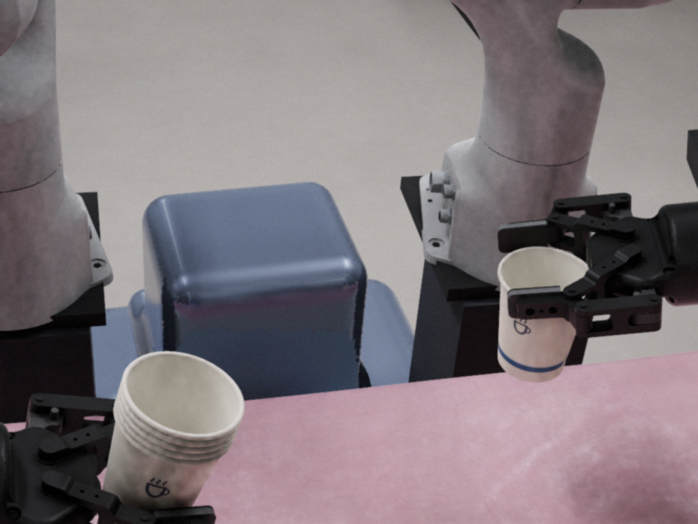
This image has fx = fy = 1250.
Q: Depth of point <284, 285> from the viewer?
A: 1214mm.
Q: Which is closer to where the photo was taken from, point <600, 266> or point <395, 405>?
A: Point <600, 266>.
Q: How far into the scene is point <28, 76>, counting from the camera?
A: 1038mm.
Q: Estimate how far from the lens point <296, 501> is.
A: 1001mm.
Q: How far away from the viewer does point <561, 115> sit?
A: 1128mm.
